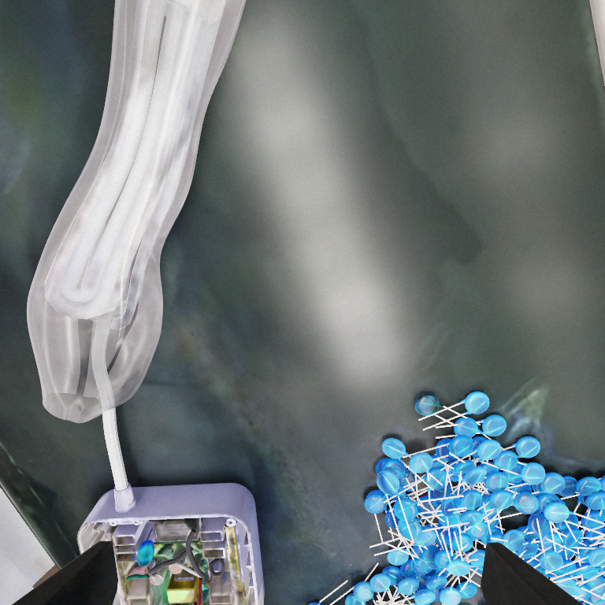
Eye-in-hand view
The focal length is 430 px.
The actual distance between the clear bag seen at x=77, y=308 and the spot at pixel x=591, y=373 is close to 27.1cm.
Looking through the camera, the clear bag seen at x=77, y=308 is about 19.5cm away.
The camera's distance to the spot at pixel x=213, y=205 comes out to 21.5cm.
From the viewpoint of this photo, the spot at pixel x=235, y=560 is 25.2cm away.
